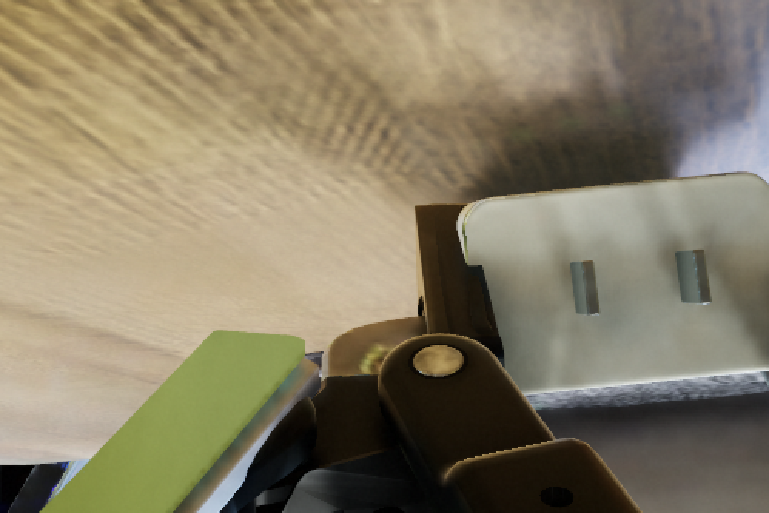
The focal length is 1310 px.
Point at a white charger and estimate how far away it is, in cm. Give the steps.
Location: (678, 296)
Endpoints: (616, 183), (637, 383)
Apparent span = sqrt((637 - 616)^2 + (383 - 183)^2) = 201 px
Physical span: about 2.3 cm
Distance from the camera = focal length * physical span / apparent span = 1310 * 2.3 / 201 = 15.0 cm
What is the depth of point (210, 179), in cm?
18.0
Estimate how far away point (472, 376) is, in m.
0.124
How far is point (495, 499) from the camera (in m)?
0.099
